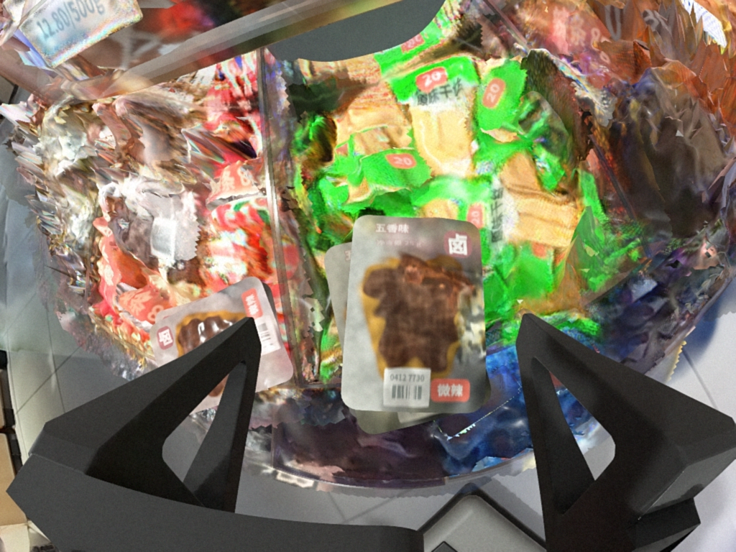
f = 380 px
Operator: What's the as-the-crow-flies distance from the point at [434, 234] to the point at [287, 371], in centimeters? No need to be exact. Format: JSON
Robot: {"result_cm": 13}
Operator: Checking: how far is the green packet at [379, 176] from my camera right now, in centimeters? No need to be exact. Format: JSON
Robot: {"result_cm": 24}
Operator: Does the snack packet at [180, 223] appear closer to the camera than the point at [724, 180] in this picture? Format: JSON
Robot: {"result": false}
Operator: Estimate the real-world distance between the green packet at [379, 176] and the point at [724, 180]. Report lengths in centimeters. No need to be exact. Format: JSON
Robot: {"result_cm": 22}
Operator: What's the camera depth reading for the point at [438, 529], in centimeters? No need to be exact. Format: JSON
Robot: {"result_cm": 80}
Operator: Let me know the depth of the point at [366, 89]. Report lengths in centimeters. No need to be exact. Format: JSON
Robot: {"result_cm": 27}
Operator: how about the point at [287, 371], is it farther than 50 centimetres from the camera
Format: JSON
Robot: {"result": false}
